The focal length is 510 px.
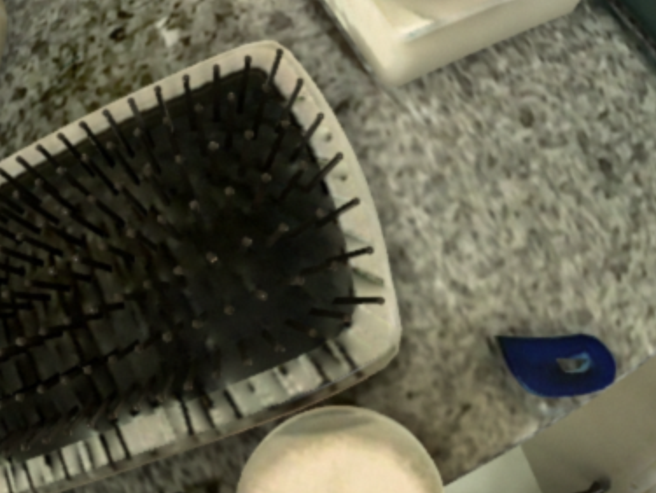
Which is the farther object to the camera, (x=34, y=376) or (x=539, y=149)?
(x=539, y=149)

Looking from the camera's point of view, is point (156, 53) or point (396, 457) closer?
point (396, 457)

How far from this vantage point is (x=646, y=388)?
38.0 centimetres

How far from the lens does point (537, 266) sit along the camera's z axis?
0.116 m

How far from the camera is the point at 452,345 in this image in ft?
0.374

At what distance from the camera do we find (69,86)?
12.9cm

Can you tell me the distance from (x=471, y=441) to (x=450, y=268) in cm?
4.1

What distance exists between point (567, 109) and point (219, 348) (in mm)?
106

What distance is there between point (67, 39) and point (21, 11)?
0.089 ft

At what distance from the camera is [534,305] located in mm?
115

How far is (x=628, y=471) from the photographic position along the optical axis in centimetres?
46.8

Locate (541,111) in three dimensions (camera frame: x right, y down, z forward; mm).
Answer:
(56, -36, 123)

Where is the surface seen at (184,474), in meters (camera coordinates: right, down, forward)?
(-0.035, 0.055, 0.111)

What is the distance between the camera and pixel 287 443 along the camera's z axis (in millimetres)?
99

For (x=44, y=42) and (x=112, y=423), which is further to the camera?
(x=44, y=42)

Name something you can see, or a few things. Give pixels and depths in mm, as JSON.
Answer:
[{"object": "white hairbrush", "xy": [28, 315], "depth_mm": 99}, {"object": "small dark blue teardrop", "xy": [543, 364], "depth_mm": 108}]

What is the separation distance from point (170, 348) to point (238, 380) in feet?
0.051

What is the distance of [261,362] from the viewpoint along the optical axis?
10.2 centimetres
